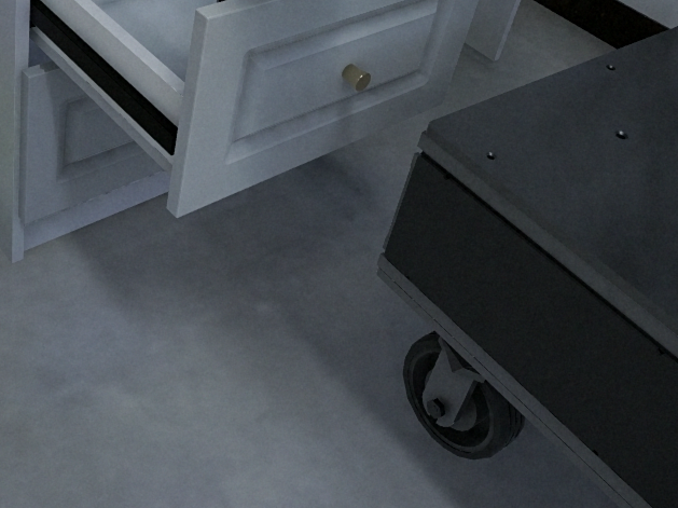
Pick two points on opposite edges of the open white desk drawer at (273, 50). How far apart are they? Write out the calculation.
Physical size ≈ 41.7 cm
Edges: (80, 88), (474, 12)
Size in the image = √((474 - 80)² + (88 - 12)²) = 401 px
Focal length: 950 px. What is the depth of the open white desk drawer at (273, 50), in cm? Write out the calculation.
Depth = focal length · physical size / size in the image = 950 · 41.7 / 401 = 98.8 cm
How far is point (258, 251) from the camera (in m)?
1.274
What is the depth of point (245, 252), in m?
1.268
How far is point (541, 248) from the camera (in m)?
0.774
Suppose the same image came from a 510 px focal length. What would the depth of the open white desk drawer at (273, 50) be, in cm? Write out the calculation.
Depth = focal length · physical size / size in the image = 510 · 41.7 / 401 = 53.0 cm
